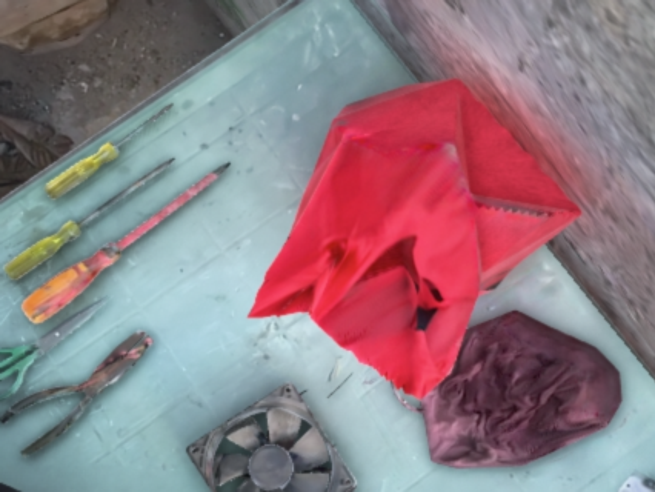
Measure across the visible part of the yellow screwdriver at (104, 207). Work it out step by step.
Actual size ~ 20.1 cm
Endpoints: (7, 274), (175, 159)
Size in pixels = sqrt((175 - 7)**2 + (274 - 159)**2) = 204 px
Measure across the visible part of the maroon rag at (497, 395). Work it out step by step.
Actual size ~ 18.7 cm
Endpoints: (425, 429), (597, 349)
Size in pixels = sqrt((597 - 425)**2 + (429 - 349)**2) = 190 px
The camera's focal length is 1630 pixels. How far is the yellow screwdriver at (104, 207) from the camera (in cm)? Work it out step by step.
Distance from the camera = focal length * actual size / size in pixels = 1630 * 20.1 / 204 = 160.6 cm
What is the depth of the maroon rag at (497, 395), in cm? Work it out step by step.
Distance from the camera = focal length * actual size / size in pixels = 1630 * 18.7 / 190 = 160.4 cm
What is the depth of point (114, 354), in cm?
159.5
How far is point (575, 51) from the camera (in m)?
1.281
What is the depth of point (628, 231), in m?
1.462
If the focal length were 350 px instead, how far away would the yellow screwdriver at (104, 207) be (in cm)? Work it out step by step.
Distance from the camera = focal length * actual size / size in pixels = 350 * 20.1 / 204 = 34.5 cm
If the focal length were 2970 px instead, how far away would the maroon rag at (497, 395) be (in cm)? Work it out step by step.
Distance from the camera = focal length * actual size / size in pixels = 2970 * 18.7 / 190 = 292.3 cm
